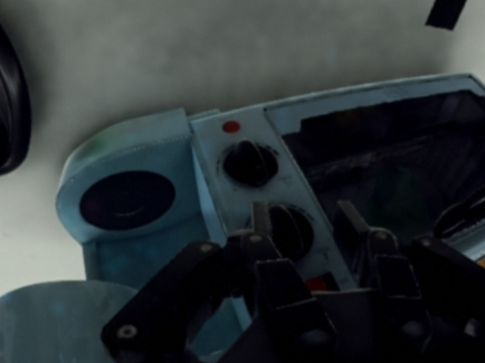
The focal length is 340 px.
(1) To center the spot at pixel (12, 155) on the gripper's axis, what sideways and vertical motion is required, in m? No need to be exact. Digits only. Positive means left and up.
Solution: +0.19, +0.03
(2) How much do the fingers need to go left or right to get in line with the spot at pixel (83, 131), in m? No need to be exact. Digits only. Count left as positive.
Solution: +0.16
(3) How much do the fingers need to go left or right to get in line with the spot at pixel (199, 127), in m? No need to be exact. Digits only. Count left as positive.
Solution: +0.06
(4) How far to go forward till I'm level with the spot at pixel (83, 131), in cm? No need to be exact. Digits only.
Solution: 10
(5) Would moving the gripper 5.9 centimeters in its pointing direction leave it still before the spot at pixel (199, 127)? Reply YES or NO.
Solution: YES
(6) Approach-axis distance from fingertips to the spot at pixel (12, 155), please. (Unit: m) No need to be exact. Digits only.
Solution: 0.05
